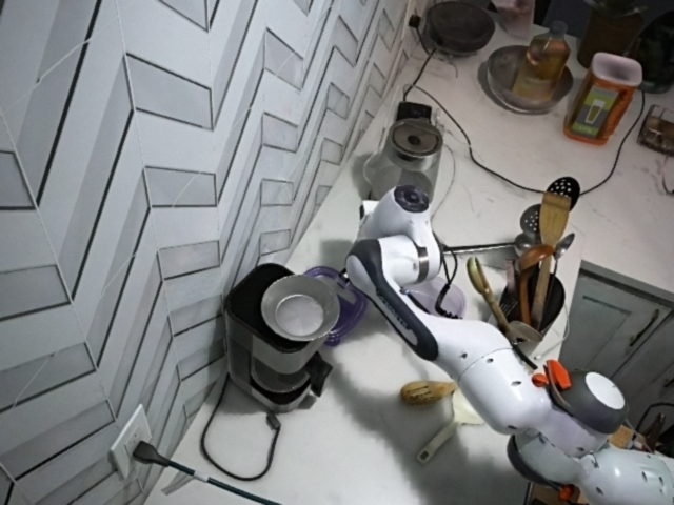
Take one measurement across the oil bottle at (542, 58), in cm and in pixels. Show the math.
True size ≈ 11.2 cm
Edge pixels: (526, 52), (564, 67)
Apparent size = √((564 − 526)² + (67 − 52)²) = 41 px
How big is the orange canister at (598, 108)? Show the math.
True size ≈ 24.4 cm
Edge pixels: (583, 141), (623, 56)
Apparent size = √((623 − 583)² + (141 − 56)²) = 94 px
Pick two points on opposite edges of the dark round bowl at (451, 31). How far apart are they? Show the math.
True size ≈ 20.1 cm
Edge pixels: (427, 31), (494, 31)
Apparent size = 494 − 427 = 67 px
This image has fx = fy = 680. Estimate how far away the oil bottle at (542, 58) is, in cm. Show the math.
Distance = focal length × true size / apparent size = 680 × 11.2 / 41 = 185.8 cm
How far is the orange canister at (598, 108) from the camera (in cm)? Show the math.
Distance = focal length × true size / apparent size = 680 × 24.4 / 94 = 176.5 cm
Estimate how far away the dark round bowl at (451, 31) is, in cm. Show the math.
Distance = focal length × true size / apparent size = 680 × 20.1 / 67 = 204.0 cm
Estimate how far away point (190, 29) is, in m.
0.720
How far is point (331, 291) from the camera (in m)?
1.176
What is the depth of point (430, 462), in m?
1.298
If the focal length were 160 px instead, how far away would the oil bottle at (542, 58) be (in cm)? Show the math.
Distance = focal length × true size / apparent size = 160 × 11.2 / 41 = 43.7 cm
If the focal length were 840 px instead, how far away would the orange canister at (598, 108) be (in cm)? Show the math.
Distance = focal length × true size / apparent size = 840 × 24.4 / 94 = 218.0 cm
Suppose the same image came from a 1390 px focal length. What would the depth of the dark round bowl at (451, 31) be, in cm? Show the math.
Distance = focal length × true size / apparent size = 1390 × 20.1 / 67 = 417.0 cm
